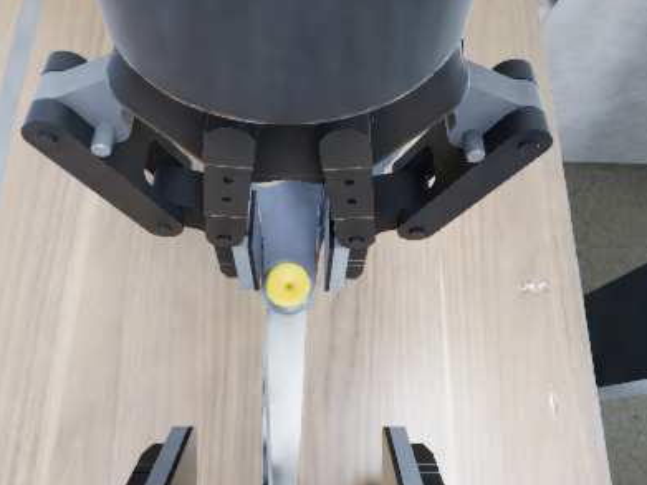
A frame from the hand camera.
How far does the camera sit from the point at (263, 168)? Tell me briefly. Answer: Approximately 15.9 cm.
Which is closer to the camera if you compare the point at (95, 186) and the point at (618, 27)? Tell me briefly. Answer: Pretty sure it's the point at (95, 186).
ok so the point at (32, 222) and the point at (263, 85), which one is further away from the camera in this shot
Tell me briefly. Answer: The point at (32, 222) is the more distant one.
